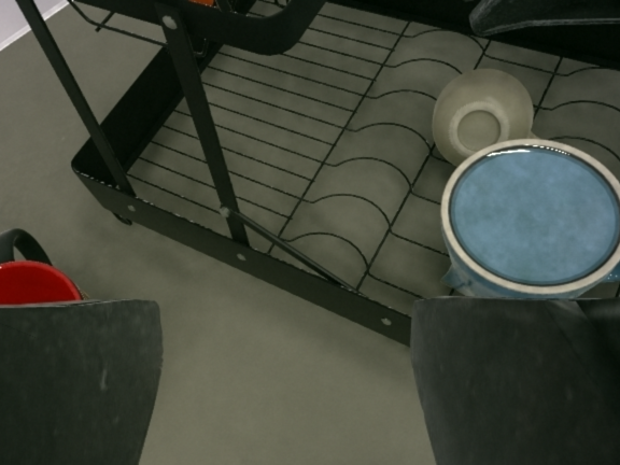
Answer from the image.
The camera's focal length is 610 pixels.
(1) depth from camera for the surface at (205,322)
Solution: 44.5 cm
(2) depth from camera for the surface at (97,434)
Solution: 7.8 cm
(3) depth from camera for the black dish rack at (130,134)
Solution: 48.7 cm
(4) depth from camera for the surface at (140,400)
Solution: 9.8 cm
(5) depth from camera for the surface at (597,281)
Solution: 30.7 cm
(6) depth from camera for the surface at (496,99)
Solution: 39.5 cm
